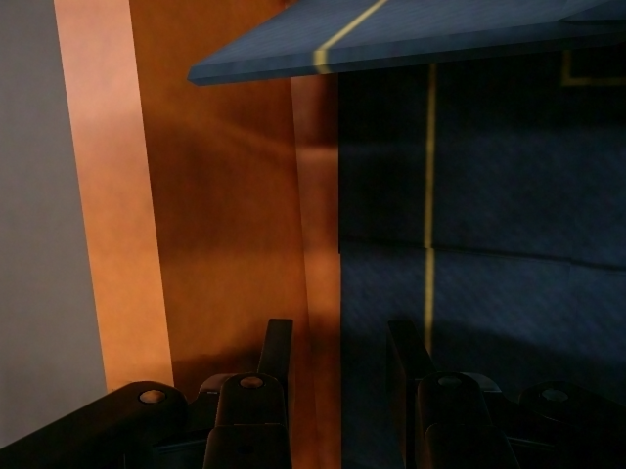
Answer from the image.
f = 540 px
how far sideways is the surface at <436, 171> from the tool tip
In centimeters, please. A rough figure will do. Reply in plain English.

I need to move sideways to line up with the surface at <436, 171>, and the move is 3 centimeters right.

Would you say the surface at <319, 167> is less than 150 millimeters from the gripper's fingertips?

yes

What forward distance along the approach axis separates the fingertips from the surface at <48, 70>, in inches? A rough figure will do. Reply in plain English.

The along-axis distance from the fingertips to the surface at <48, 70> works out to 4 inches.

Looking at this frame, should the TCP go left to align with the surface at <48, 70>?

yes

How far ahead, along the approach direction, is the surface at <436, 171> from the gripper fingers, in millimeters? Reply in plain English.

The forward distance from the fingertips along the approach axis to the surface at <436, 171> is 8 millimeters.

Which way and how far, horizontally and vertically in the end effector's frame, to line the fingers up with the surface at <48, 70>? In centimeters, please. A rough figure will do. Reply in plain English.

The in-plane displacement from the gripper axis to the surface at <48, 70> amounts to 12 centimeters left and 9 centimeters up.

